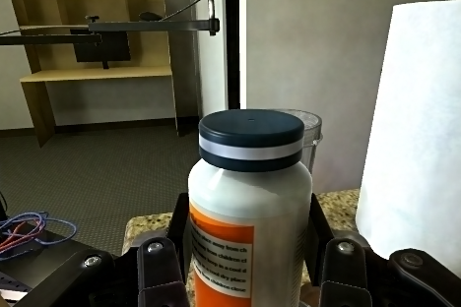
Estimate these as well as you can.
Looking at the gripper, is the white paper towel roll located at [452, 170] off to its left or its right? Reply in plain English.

Measured against the claw, the white paper towel roll lies right.

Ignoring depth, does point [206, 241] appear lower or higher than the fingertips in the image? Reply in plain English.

Point [206, 241] is lower in the image.

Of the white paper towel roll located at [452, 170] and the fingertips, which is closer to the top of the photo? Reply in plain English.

The white paper towel roll located at [452, 170] is closer to the top edge than the fingertips.

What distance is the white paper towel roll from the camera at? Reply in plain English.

Relative to the camera, the white paper towel roll sits at a depth of 12.0 inches.

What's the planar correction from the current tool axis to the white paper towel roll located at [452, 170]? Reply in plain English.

The sideways and vertical offset from the gripper's axis to the white paper towel roll located at [452, 170] is 8.1 inches to the right and 1.9 inches down.

